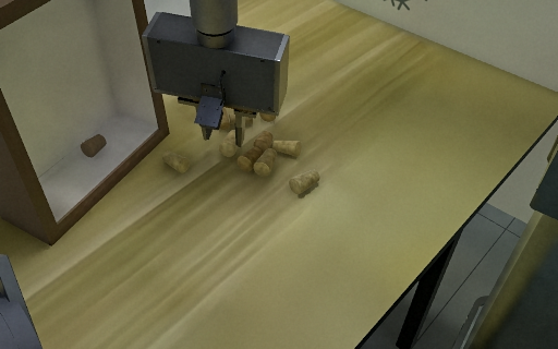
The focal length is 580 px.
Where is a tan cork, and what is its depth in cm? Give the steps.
Position in the image: (264, 166)
Edges: (257, 174), (275, 150)
Apparent size = √((275 - 257)² + (174 - 150)²) = 30 px
True size ≈ 4.0 cm
Distance = focal length × true size / apparent size = 580 × 4.0 / 30 = 77.3 cm
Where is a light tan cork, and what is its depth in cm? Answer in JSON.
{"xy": [231, 146], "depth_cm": 75.6}
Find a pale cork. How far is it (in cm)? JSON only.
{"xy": [290, 147], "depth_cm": 76.4}
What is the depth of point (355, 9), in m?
1.061
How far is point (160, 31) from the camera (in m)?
0.621
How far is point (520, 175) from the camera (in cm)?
105.4
